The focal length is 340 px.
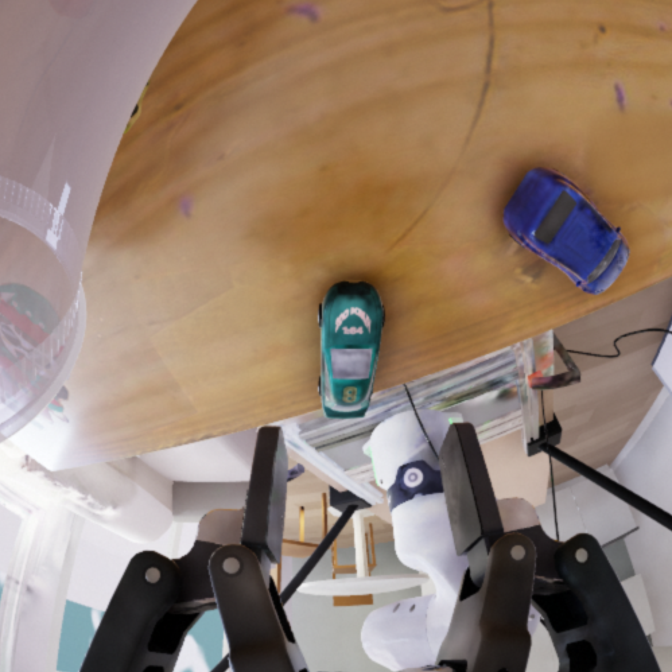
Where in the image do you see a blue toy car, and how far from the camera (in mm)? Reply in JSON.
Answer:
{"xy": [598, 255], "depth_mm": 92}

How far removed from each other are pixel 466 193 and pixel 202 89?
0.09 metres

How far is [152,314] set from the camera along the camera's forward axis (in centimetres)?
13.2

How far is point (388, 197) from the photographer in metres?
0.10

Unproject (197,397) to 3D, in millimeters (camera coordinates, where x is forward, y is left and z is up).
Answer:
(169, 75, -34)

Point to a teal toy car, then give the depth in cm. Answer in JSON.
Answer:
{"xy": [344, 391], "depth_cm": 13.3}

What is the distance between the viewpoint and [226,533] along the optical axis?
7.0cm

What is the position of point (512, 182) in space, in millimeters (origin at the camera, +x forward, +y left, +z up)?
(100, -63, 55)

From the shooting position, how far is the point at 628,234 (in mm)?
110

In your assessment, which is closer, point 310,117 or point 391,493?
point 310,117

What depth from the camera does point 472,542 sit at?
0.233 feet

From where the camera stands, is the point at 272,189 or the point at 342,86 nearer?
the point at 342,86

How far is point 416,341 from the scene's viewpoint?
147 mm

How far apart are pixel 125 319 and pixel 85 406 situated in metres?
0.10

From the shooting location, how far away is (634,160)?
0.285 feet

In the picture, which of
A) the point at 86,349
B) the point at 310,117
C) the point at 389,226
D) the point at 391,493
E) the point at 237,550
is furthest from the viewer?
the point at 391,493

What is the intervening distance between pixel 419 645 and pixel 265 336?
419mm

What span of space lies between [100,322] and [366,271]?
12.6 centimetres

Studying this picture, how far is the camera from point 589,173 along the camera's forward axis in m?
0.09
